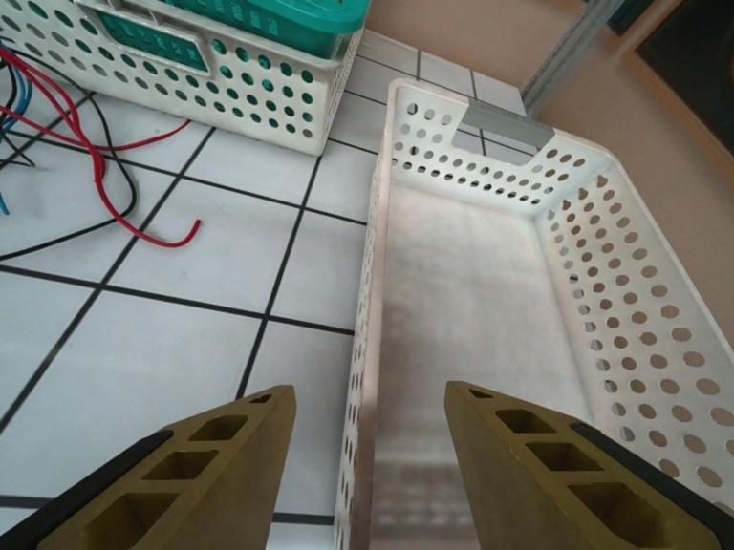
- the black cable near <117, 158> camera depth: 0.178m
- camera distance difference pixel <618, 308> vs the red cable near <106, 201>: 0.024m
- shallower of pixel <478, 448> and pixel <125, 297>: pixel <478, 448>
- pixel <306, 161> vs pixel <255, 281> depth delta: 0.061m
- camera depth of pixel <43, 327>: 0.131m
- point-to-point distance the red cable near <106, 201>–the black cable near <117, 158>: 0.050m
